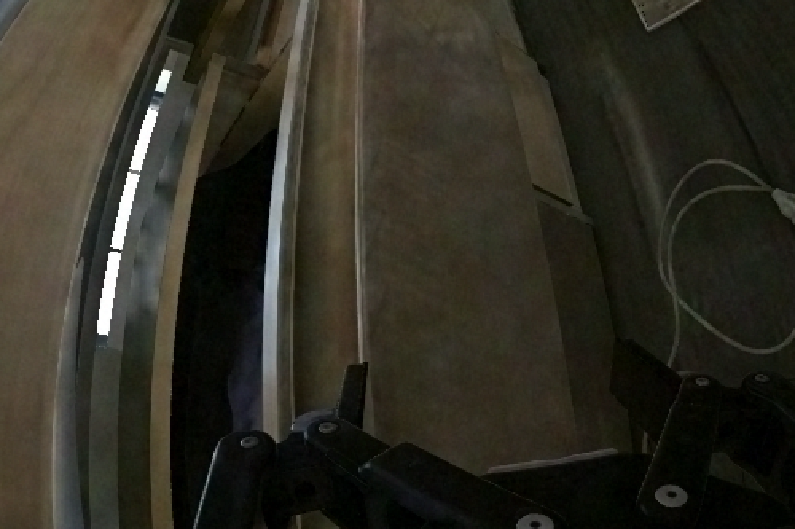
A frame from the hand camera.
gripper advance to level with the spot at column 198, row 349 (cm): 31.5
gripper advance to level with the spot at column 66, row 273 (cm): 6.0
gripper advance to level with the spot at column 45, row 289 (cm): 4.8
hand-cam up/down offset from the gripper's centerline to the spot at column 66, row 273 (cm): up: 2.1
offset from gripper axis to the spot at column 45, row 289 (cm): left: 22.6 / up: 1.5
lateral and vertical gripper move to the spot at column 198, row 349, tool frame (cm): left: 26.2 / down: 13.3
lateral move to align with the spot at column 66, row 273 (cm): left: 21.8
